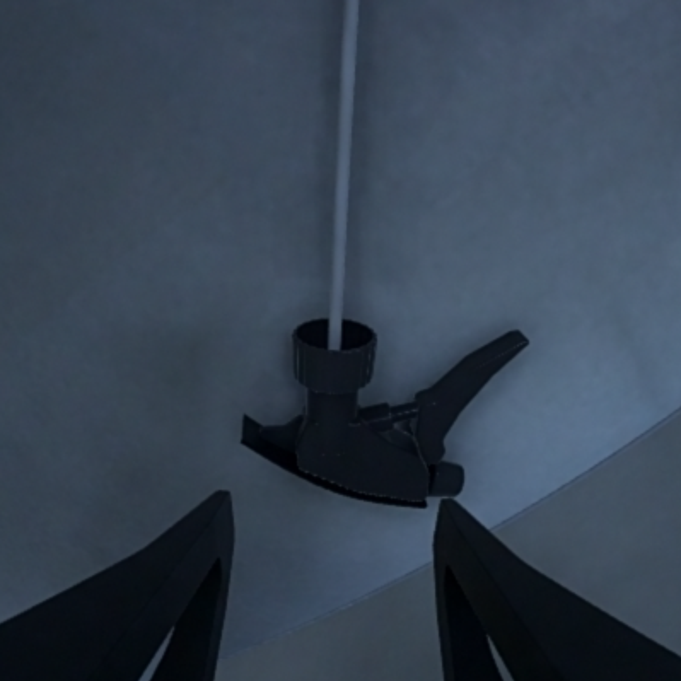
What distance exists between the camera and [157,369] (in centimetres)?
20.9

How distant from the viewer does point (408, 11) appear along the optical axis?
154 millimetres

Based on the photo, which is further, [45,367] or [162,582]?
[45,367]

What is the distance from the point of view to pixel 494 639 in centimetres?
7.1

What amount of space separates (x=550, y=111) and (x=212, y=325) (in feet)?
0.463

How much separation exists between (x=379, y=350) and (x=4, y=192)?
15.6 cm

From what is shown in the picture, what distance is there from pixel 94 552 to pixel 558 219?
265mm

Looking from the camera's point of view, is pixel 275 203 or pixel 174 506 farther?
pixel 174 506

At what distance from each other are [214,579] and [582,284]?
161mm

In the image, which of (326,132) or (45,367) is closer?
(326,132)

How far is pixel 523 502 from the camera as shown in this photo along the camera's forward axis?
23.4cm

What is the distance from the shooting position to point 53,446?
0.743 ft

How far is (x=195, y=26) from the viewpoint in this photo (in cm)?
15.6

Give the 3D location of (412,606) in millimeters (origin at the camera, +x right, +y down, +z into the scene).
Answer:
(33, 124, 236)

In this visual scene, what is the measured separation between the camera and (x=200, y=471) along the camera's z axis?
0.229m

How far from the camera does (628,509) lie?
19.7cm

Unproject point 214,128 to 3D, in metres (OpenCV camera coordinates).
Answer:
(-0.042, -0.070, 0.171)
